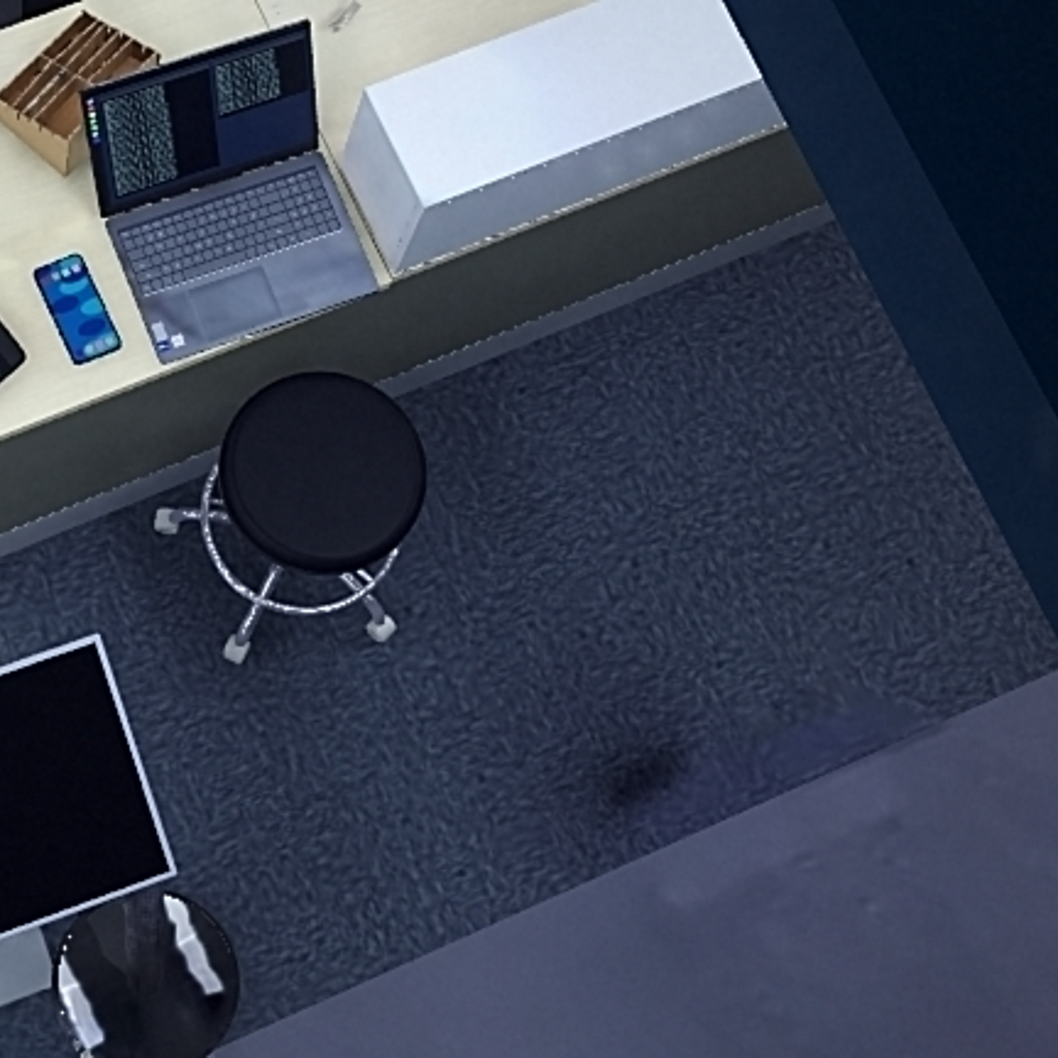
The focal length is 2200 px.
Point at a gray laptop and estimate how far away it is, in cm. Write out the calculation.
Pixel: (300, 221)
Opposite edges: (186, 56), (271, 327)
Size in pixels = sqrt((271 - 186)^2 + (327 - 56)^2) = 284 px
Real size ≈ 41.9 cm
Depth = focal length * real size / size in pixels = 2200 * 41.9 / 284 = 324.6 cm
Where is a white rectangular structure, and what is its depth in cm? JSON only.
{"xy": [442, 175], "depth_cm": 312.7}
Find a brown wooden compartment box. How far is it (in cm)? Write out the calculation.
Pixel: (86, 67)
Opposite edges: (24, 142), (119, 33)
Size in pixels = sqrt((119 - 24)^2 + (142 - 33)^2) = 145 px
Real size ≈ 21.9 cm
Depth = focal length * real size / size in pixels = 2200 * 21.9 / 145 = 332.3 cm
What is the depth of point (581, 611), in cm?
400.1
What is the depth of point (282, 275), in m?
3.327
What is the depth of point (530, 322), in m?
3.984
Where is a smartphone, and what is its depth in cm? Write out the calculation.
Pixel: (86, 314)
Opposite edges: (54, 259), (99, 357)
Size in pixels = sqrt((99 - 54)^2 + (357 - 259)^2) = 108 px
Real size ≈ 16.8 cm
Depth = focal length * real size / size in pixels = 2200 * 16.8 / 108 = 342.2 cm
